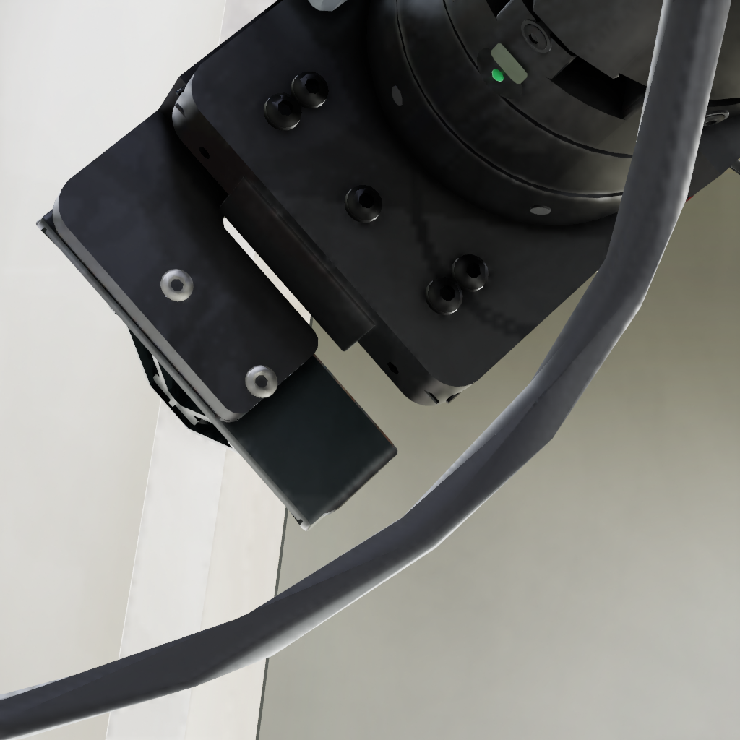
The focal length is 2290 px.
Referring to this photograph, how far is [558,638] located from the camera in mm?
1173

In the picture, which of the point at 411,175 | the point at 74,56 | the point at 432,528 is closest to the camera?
the point at 432,528

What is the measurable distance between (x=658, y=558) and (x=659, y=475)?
0.158 feet

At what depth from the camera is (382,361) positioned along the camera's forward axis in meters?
0.362

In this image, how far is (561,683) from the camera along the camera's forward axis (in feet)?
3.808

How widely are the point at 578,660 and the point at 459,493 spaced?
3.148 ft

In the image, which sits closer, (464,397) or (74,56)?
(74,56)

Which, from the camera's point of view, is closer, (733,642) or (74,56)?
(74,56)

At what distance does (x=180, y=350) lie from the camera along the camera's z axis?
0.362 metres

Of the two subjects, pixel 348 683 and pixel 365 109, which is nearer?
pixel 365 109

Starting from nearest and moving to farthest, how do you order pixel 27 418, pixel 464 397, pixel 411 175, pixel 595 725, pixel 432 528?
1. pixel 432 528
2. pixel 411 175
3. pixel 27 418
4. pixel 595 725
5. pixel 464 397

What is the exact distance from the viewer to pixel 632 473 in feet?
3.989

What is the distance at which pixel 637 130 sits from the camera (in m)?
0.325

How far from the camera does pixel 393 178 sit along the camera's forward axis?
359 mm

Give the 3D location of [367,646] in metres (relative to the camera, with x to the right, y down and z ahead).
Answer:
(-0.001, 0.142, 1.173)

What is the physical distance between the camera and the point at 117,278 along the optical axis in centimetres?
36.2

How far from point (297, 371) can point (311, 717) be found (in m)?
0.801

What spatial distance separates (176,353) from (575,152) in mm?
73

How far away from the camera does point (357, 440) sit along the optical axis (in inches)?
14.73

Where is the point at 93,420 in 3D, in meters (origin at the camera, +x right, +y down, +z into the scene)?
(-0.072, 0.013, 0.592)

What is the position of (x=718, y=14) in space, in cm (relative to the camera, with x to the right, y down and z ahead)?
(3.2, -3.3, 21.0)

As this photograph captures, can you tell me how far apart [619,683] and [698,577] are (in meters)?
0.073

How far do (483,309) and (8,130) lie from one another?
308mm
